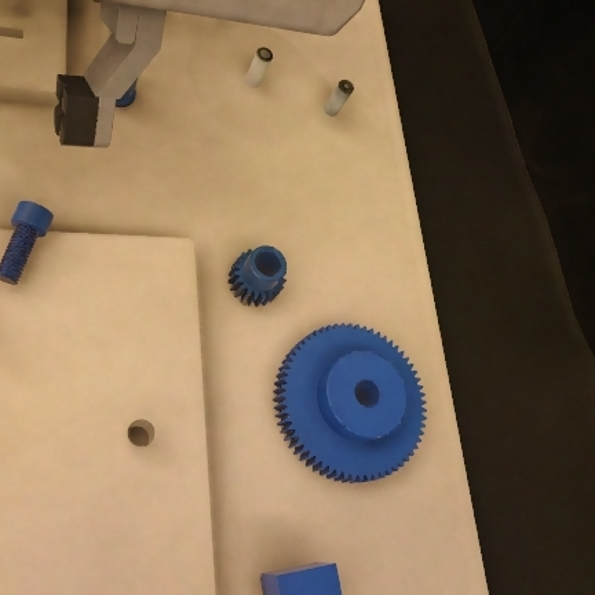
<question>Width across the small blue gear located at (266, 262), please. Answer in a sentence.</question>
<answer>In reality, the small blue gear located at (266, 262) is 0.9 in wide.</answer>
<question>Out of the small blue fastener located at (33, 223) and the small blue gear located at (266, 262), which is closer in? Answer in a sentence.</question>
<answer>Of the small blue fastener located at (33, 223) and the small blue gear located at (266, 262), the camera is closer to the small blue fastener.</answer>
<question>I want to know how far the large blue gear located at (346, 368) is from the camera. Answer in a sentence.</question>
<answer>The large blue gear located at (346, 368) appears at a camera distance of 9.8 in.</answer>
